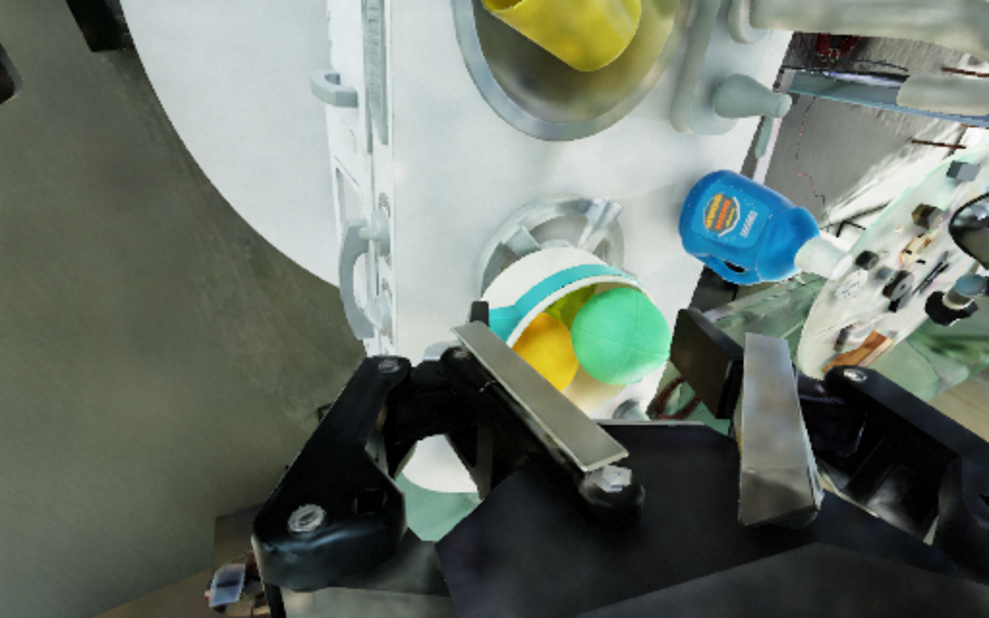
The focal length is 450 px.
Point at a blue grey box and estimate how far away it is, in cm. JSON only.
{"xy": [223, 584], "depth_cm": 160.3}
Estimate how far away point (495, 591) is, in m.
0.064
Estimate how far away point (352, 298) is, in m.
0.431
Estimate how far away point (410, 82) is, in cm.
25.0
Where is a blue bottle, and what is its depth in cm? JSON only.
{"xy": [758, 244], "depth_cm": 32.7}
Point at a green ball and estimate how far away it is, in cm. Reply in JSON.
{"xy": [617, 327], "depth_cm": 26.5}
